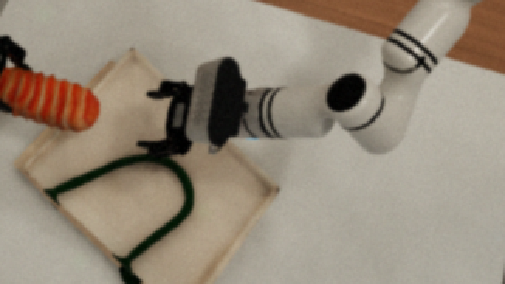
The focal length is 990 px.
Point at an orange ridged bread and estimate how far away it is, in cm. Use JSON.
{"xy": [24, 93], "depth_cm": 133.6}
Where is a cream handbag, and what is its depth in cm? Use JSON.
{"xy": [149, 159], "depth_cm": 144.7}
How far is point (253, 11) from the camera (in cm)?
158.5
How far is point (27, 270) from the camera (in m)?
1.443
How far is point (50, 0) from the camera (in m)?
1.553
